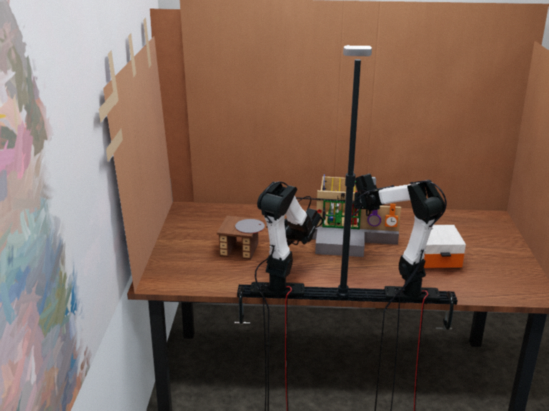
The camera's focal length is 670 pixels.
how far is it the flat round disc at (249, 223) to the desk at (225, 230)
Answer in meters.
0.11 m
Report the depth value at the flat round disc at (249, 223). Answer in meters.
2.75 m
Distance from camera to the spot at pixel (120, 182): does it exceed 5.3 m?
no
The spot at pixel (179, 162) is how far from the spot at pixel (437, 33), in meters?
1.30 m
So how far away from us is the spot at pixel (100, 203) in this picture, in meters?
2.21 m
depth of the desk at (225, 230)
Answer in meters.
2.71 m
I'm wondering how far the spot at pixel (120, 182) is from the spot at pixel (178, 296). Answer in meters.
0.49 m
Depth estimate for the spot at pixel (437, 33), please. Answer in meters.
2.81 m
